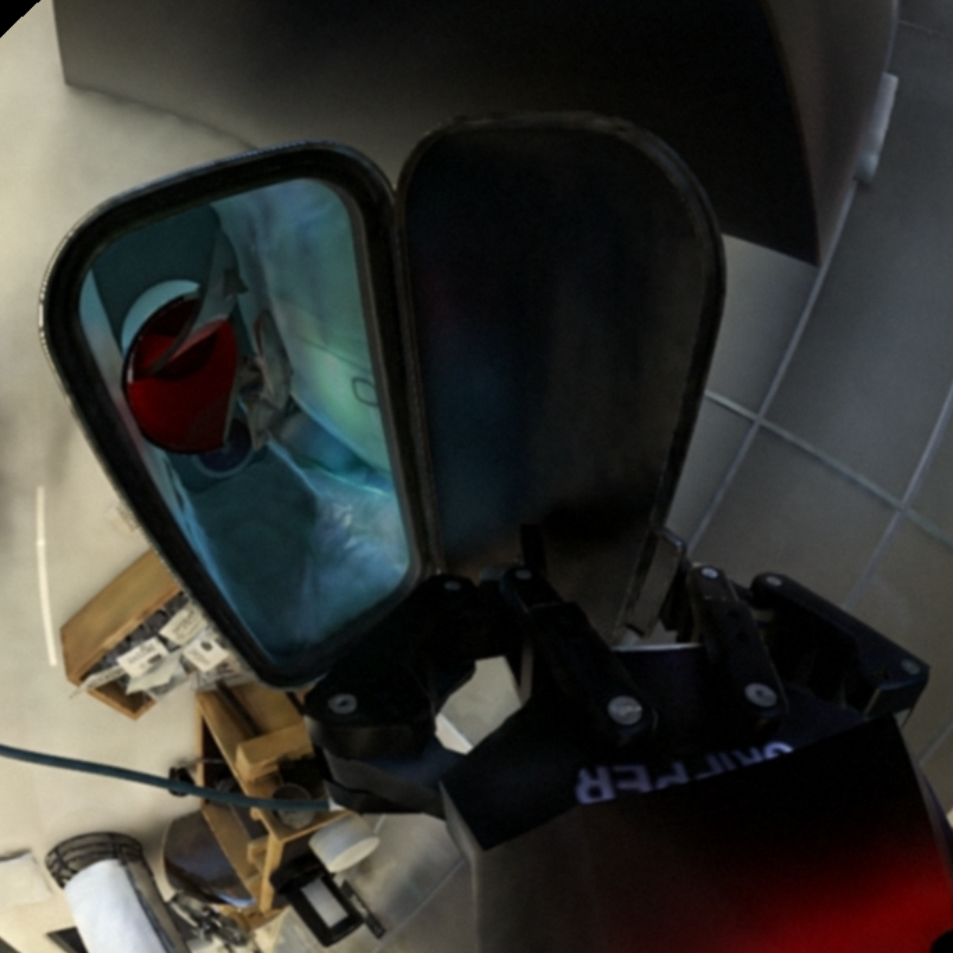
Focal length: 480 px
Q: do i go right to grab the surface at (2, 451)?
A: No.
Q: The surface at (20, 413) sits on which side of the fingers, left or right?
A: left
Q: The surface at (20, 413): how far above or below the gripper axis, as the wrist camera sees it? [centimeters] A rough figure will do.
A: up: 7
Q: What distance along the pointing axis separates the jaws from the surface at (2, 451)? [centimeters] A rough figure will do.
A: 5
Q: Say the move that gets the fingers lined up with the surface at (459, 447). [centimeters] A rough figure will do.
A: left: 5 and up: 3
